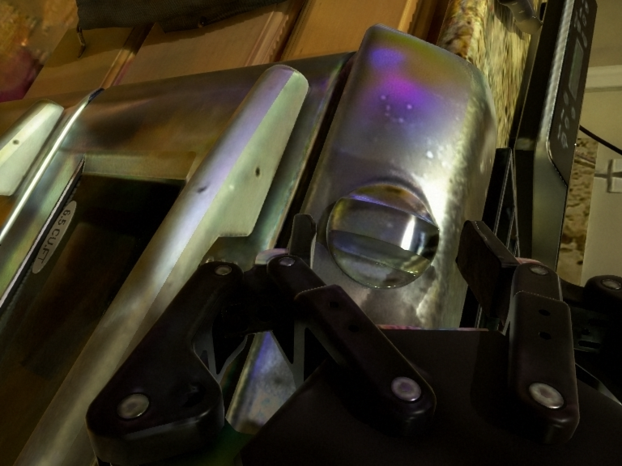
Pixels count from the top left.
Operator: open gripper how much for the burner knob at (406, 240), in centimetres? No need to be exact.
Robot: Roughly 5cm.
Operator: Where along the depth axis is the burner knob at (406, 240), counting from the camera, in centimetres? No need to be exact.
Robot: The camera is 16cm from the burner knob at (406, 240).
